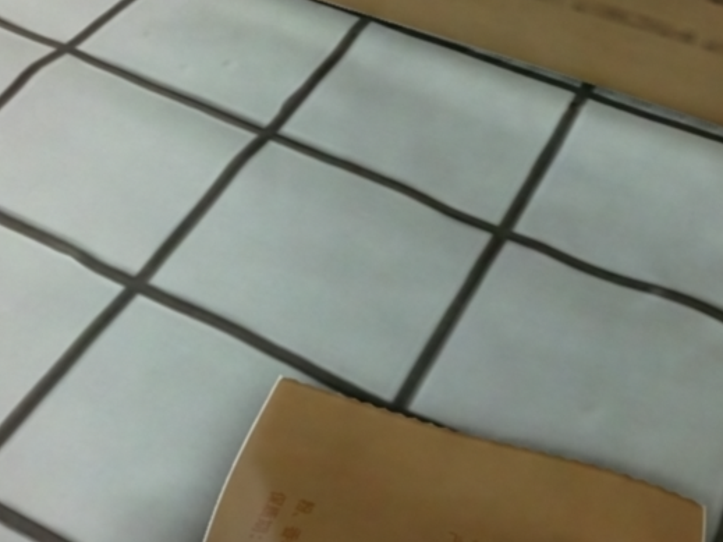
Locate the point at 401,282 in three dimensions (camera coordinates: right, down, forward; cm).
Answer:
(0.7, 0.2, 13.8)

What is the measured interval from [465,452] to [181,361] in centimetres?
4.5

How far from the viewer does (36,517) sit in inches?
4.48

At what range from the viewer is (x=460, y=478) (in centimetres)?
11.0

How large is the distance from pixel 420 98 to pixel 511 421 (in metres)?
0.070

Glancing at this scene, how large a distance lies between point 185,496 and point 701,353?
7.9 cm

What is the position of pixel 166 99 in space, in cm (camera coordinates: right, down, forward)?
(-3.7, -3.3, 16.4)

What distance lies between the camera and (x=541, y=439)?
12.0 centimetres

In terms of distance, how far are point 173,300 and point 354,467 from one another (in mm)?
44

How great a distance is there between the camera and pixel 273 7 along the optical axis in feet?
0.594

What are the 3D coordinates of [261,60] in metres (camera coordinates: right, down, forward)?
(-0.020, -0.042, 0.171)

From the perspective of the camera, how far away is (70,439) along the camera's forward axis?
0.397 feet

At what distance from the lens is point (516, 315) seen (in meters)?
0.133

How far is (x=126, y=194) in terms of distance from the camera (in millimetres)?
149

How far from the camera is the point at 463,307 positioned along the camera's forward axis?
0.441 feet

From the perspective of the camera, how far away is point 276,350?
0.427 ft
